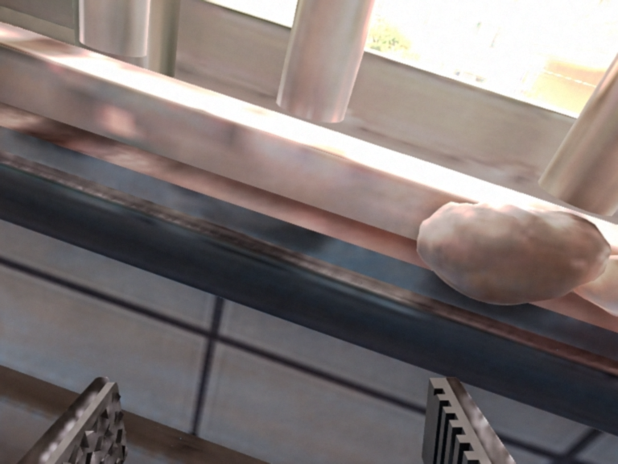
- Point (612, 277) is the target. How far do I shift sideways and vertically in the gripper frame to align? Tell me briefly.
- You'd move 9.8 cm to the right and 2.8 cm up.
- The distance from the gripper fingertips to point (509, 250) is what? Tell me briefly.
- approx 7.5 cm
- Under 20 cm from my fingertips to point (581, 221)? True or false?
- true
